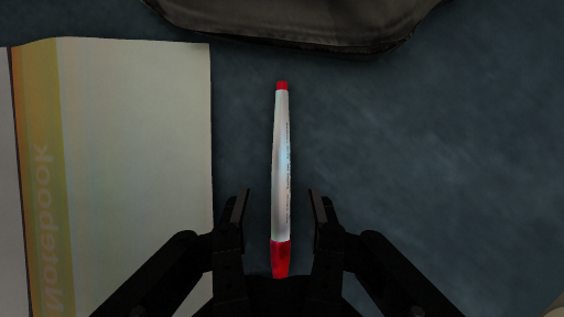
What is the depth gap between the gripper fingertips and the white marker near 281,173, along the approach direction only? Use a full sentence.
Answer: In the pointing direction, the distance still to close between the jaws and the white marker near 281,173 is 24 mm.
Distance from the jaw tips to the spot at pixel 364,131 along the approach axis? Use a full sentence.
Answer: The forward distance from the fingertips along the gripper's axis to the spot at pixel 364,131 is 47 mm.
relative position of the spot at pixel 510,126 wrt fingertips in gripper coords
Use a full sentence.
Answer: Your fingertips get to the spot at pixel 510,126 if you move the hand 170 mm to the right, 37 mm up and 47 mm forward.
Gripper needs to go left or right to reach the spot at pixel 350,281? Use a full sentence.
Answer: To bring the tool in line with the spot at pixel 350,281, nudge it right.
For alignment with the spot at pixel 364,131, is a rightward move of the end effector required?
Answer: yes
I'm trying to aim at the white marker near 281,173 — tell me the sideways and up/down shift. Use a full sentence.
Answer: Aligning the claw with the white marker near 281,173 in the end effector's frame takes 1 mm to the right and 10 mm up.
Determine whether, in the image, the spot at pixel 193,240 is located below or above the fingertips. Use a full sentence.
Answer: The spot at pixel 193,240 appears below the fingertips in the image.
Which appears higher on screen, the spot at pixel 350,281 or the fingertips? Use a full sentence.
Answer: The fingertips are higher in the camera image.
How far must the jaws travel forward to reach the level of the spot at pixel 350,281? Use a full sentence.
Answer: The axial distance from the jaws to the spot at pixel 350,281 is 7 mm.
